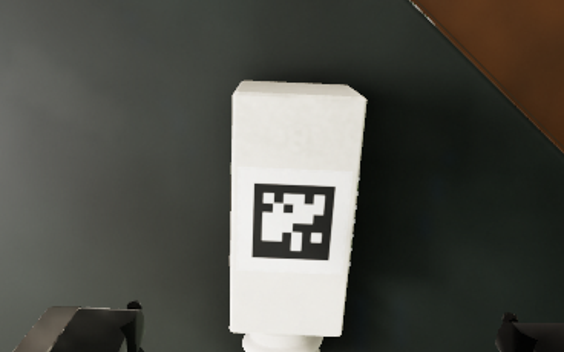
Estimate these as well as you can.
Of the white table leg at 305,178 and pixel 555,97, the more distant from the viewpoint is pixel 555,97.
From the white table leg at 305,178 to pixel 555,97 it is 897 millimetres.
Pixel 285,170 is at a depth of 120 millimetres.
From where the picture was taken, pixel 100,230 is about 155 millimetres away.
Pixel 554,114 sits 892 millimetres from the camera.
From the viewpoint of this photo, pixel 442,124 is 149 millimetres away.
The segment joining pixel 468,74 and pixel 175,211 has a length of 92 millimetres.
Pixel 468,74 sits 145 millimetres from the camera.
